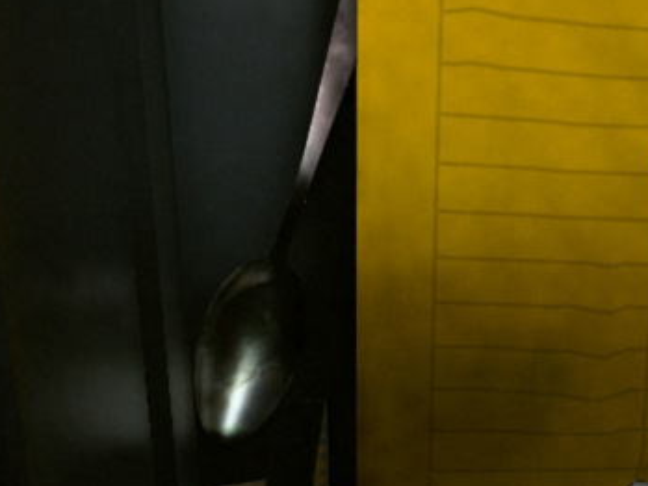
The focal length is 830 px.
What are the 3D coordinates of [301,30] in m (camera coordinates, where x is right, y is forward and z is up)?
(-0.007, 0.258, 0.065)

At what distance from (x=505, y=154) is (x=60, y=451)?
3.85 inches

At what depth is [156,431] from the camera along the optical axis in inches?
8.57

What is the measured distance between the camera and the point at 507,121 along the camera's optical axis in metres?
0.162

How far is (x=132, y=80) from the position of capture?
0.203 metres

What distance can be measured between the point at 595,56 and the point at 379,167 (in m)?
0.047

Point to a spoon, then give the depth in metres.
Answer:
(244, 355), 0.276 metres

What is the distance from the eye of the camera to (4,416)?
109mm

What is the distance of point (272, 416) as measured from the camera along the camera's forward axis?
284 mm

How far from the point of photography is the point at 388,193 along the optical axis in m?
0.162

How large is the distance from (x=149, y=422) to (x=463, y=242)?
9.8 centimetres

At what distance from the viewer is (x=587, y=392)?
0.178 meters

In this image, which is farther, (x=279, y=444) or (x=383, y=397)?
(x=383, y=397)

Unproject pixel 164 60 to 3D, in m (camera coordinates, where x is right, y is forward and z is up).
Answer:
(-0.048, 0.253, 0.055)

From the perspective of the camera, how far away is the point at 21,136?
11.9 centimetres

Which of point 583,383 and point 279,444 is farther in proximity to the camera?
point 583,383

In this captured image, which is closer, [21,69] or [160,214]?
[21,69]

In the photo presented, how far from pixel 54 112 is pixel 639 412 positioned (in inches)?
5.31
